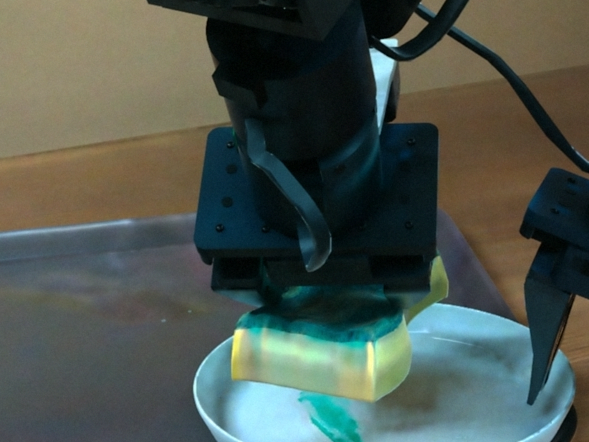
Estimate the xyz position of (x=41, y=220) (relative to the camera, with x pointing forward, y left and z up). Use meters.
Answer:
(0.918, 0.166, 0.000)

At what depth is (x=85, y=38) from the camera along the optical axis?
3.273ft

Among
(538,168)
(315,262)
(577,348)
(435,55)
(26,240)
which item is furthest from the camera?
(435,55)

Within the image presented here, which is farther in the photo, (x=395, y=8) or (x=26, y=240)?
(x=26, y=240)

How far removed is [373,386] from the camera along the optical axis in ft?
1.984

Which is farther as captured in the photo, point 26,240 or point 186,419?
point 26,240

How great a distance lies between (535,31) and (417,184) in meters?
0.569

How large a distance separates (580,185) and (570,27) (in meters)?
0.516

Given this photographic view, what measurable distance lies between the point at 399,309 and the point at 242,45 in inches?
6.88

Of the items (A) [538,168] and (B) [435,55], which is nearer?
(A) [538,168]

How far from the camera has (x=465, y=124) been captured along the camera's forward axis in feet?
3.424

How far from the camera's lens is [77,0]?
0.984 meters

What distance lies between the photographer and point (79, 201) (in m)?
0.943

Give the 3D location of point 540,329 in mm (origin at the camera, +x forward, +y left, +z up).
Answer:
(621, -109, -48)

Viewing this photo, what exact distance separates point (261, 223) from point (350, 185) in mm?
52

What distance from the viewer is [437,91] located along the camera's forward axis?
1105mm

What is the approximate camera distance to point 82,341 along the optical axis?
2.540 feet

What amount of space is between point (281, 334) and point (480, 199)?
34.4 cm

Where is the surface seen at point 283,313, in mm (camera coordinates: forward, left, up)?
(622, 5, -41)

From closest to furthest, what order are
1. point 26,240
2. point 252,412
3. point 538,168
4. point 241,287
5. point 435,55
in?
1. point 241,287
2. point 252,412
3. point 26,240
4. point 538,168
5. point 435,55

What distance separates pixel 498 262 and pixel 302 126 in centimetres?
36.0

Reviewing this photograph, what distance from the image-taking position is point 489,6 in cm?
109.8

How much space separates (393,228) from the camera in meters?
0.576
